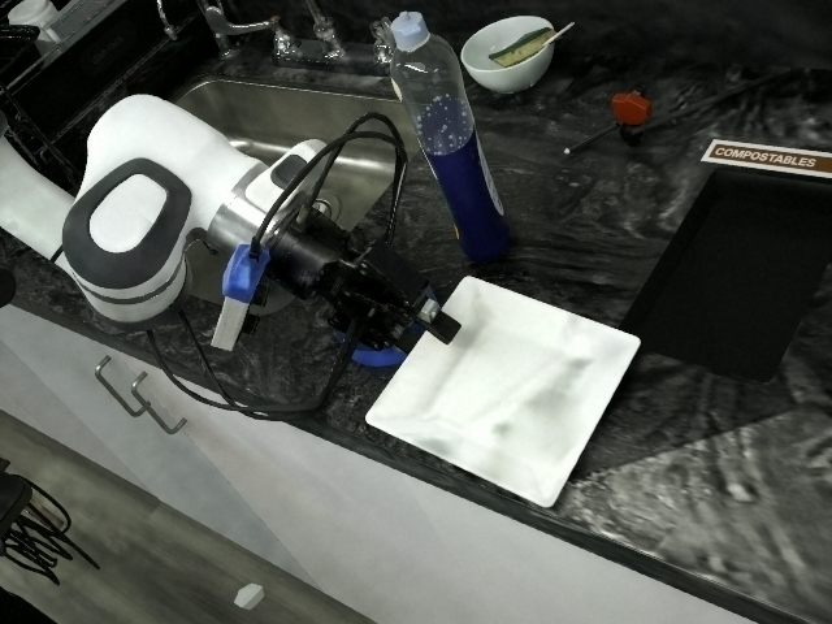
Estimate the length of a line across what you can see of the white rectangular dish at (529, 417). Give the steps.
Actual size ≈ 17.9 cm
Edge pixels: (419, 340), (596, 425)
Size in pixels = √((596 − 419)² + (425 − 340)²) = 196 px
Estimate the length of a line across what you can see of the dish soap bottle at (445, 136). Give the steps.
Actual size ≈ 5.5 cm
Edge pixels: (420, 145), (475, 126)
Size in pixels = √((475 − 420)² + (145 − 126)²) = 58 px
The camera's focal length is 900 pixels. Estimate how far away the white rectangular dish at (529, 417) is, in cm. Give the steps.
Depth = focal length × actual size ÷ size in pixels = 900 × 17.9 ÷ 196 = 82.2 cm
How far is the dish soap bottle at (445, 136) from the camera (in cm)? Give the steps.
Depth = focal length × actual size ÷ size in pixels = 900 × 5.5 ÷ 58 = 85.3 cm
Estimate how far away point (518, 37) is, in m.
1.171
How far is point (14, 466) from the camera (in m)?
2.318
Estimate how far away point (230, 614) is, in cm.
180.9
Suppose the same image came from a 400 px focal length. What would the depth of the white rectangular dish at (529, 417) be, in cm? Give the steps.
Depth = focal length × actual size ÷ size in pixels = 400 × 17.9 ÷ 196 = 36.5 cm
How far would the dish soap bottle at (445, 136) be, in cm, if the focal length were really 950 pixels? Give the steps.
Depth = focal length × actual size ÷ size in pixels = 950 × 5.5 ÷ 58 = 90.1 cm
